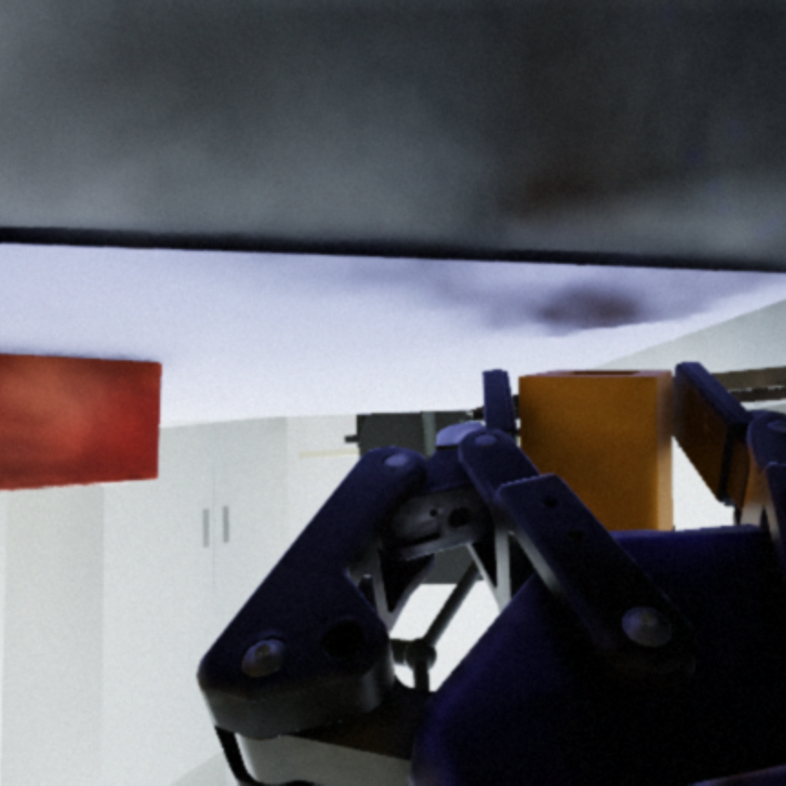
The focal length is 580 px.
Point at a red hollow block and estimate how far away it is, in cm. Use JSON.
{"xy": [75, 423], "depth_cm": 16.2}
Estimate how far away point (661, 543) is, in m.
0.10
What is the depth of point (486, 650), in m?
0.08
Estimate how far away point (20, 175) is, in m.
0.07
